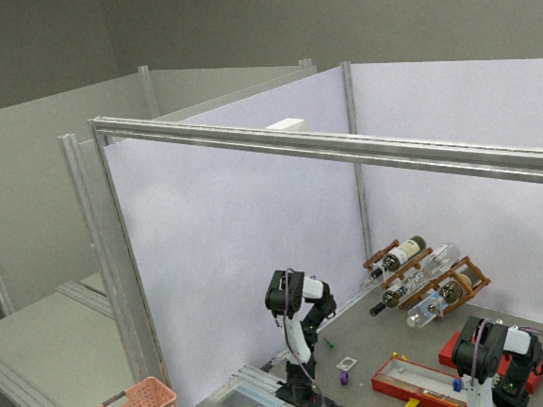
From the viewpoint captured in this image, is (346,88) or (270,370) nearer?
(270,370)

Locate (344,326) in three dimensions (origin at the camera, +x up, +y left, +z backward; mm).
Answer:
(-472, -280, -2289)

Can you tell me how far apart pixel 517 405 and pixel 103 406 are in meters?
1.233

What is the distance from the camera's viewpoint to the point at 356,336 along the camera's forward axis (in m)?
2.210

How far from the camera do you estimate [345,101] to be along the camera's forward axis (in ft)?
7.707

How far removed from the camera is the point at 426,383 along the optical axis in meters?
1.889

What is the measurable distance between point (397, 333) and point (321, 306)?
0.374 metres

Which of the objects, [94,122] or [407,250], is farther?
[407,250]

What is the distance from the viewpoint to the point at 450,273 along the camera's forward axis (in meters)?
2.071

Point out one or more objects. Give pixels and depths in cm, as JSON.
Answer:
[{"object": "pink basket", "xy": [153, 390], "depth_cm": 200.8}, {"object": "dark green wine bottle", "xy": [394, 255], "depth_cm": 221.1}, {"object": "clear glass bottle", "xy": [438, 263], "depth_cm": 210.6}]

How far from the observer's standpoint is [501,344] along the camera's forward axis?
1349 mm

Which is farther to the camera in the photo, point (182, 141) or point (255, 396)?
point (255, 396)

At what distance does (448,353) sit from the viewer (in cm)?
194.9

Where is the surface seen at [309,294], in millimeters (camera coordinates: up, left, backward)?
(-288, -121, -1896)

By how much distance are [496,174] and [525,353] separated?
0.833m

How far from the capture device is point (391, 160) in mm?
980

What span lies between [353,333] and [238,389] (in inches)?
18.79

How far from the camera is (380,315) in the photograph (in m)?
2.315
